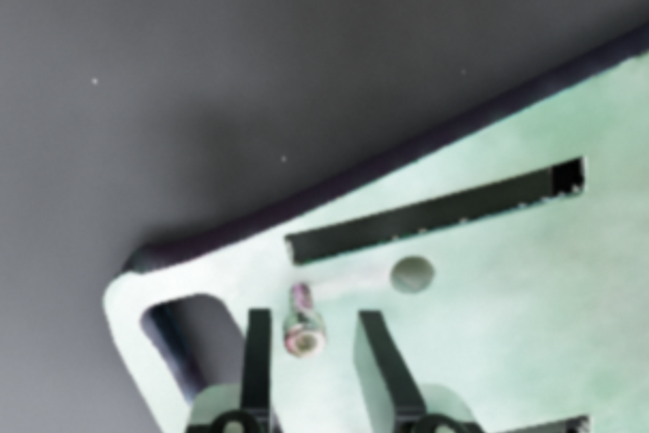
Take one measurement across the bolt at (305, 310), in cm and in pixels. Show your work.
True size ≈ 2.3 cm
Opposite edges: (305, 285), (305, 357)
Size in the image = 357 - 285 = 72 px
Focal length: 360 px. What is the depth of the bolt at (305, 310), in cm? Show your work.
Distance = focal length * true size / size in the image = 360 * 2.3 / 72 = 11.5 cm
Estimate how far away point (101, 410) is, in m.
0.170
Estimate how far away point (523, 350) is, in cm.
13.5
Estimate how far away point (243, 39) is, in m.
0.120
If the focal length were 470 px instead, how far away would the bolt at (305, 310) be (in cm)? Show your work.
Distance = focal length * true size / size in the image = 470 * 2.3 / 72 = 15.0 cm
